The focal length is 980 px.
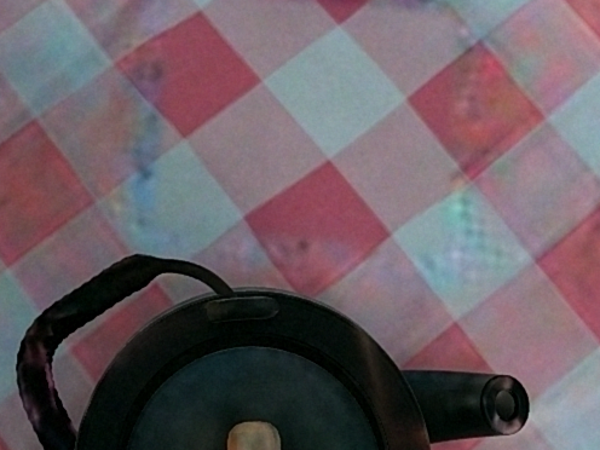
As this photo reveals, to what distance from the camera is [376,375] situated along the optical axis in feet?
0.760

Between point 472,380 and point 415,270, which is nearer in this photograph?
point 472,380

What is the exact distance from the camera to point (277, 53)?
30.8 centimetres

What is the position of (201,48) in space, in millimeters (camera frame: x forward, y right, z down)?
(307, -31, -55)

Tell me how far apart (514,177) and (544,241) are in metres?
0.021

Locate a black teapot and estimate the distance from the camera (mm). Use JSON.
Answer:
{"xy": [399, 404], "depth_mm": 231}

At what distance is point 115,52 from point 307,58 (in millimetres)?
60

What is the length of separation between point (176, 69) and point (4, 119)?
0.055m

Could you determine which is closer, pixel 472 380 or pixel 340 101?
pixel 472 380

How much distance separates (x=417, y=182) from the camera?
11.95 inches

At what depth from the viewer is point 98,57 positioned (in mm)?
305

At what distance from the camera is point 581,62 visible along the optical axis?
31.3 centimetres

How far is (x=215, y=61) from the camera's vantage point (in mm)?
306

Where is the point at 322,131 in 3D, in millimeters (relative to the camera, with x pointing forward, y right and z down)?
(304, 7, -29)

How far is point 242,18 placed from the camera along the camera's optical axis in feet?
1.015

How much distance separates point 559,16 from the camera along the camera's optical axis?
315 millimetres

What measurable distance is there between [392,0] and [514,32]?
0.040m
